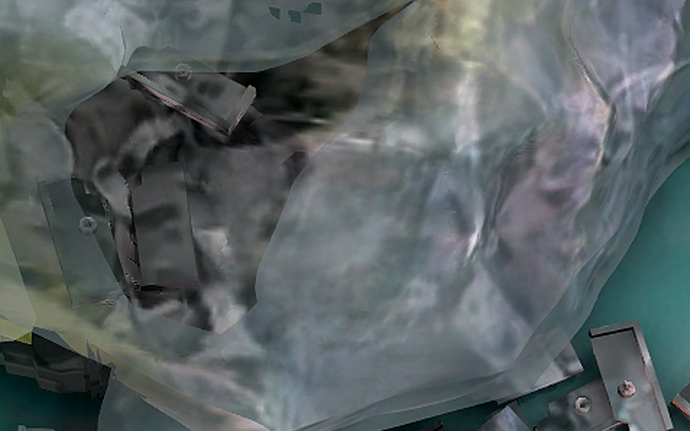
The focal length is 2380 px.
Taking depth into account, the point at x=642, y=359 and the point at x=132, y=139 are 9.9 centimetres apart.
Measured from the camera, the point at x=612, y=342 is 41.7 centimetres away.
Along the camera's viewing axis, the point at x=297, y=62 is 39.2 centimetres out.
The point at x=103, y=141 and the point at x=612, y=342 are 9.9 centimetres apart.
